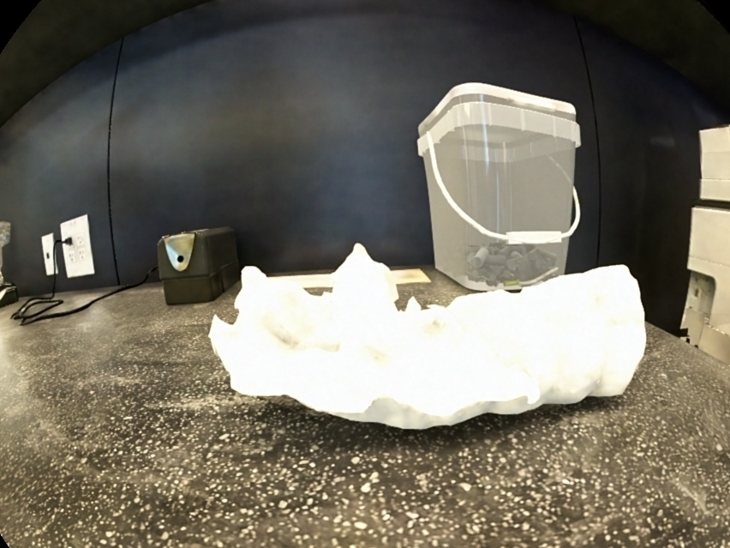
A straight line from the black pencil sharpener at (183,269) to the clear plastic bucket at (499,148) would be 42 centimetres long.
The long white crumpled paper at (266,343) appears at a camera distance of 12 centimetres.
The estimated depth of the black pencil sharpener at (183,269) from the camera is 37 centimetres.
The clear plastic bucket at (499,148) sits 30 centimetres from the camera.
Taking the spot at pixel (554,544) as the reference, the spot at pixel (340,12) is farther away by 41 centimetres.
The camera is separated from the black power cord at (71,312) by 35 centimetres.
Behind the spot at pixel (283,442), at a greater camera distance, sits the spot at pixel (140,387), by 4 centimetres.
The spot at pixel (542,9) lies at roughly 45 centimetres from the camera.
